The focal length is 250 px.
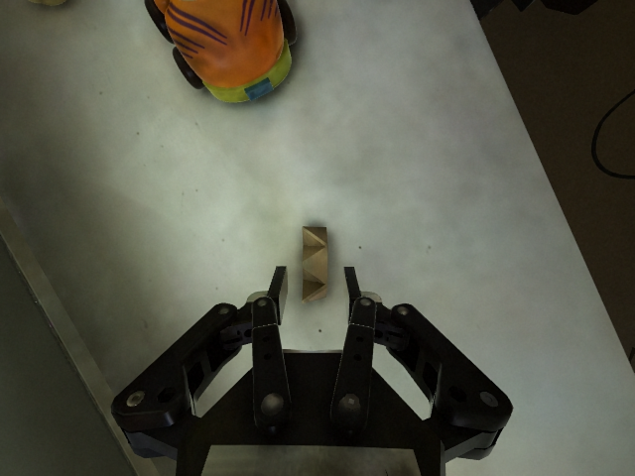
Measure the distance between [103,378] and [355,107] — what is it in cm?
34.0

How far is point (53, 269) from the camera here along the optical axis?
223 mm

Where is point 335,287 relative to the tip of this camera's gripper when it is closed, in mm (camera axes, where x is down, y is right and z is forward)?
(17, 19, 48)

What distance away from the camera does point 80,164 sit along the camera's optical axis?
8.61 inches

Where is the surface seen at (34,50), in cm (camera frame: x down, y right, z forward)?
(-16.4, -24.7, 21.3)

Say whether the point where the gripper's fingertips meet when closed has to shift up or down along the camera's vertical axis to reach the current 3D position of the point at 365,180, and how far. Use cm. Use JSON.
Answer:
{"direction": "up", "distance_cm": 8.0}

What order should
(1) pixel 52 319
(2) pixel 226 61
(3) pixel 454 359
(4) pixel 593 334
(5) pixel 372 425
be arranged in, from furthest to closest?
(4) pixel 593 334 > (1) pixel 52 319 > (2) pixel 226 61 > (3) pixel 454 359 > (5) pixel 372 425

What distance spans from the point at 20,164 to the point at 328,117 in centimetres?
27.8

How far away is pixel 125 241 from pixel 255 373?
20.7cm

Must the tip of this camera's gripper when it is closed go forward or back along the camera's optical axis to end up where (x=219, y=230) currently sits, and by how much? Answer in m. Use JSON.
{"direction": "forward", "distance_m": 0.044}

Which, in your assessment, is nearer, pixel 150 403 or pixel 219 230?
pixel 150 403

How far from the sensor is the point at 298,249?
22.5cm

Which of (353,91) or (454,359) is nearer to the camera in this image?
(454,359)

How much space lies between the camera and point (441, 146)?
0.727 feet

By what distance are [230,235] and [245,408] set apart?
0.530 ft

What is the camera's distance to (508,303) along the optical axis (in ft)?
0.753

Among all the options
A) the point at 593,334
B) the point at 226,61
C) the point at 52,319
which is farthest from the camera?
the point at 593,334

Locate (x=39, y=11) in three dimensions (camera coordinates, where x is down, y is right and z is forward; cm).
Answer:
(-19.6, -24.0, 21.2)

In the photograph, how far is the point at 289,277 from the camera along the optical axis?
0.226 metres

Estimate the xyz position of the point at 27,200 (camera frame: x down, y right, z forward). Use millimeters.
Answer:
(-33, -260, 220)

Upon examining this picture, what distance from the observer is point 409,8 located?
21.5 cm

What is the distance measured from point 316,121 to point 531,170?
0.201m

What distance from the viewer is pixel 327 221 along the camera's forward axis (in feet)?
0.734

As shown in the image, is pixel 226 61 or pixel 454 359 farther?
pixel 226 61

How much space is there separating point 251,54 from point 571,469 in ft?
1.526

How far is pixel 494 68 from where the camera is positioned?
219 millimetres

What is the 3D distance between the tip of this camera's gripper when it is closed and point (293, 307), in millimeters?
64
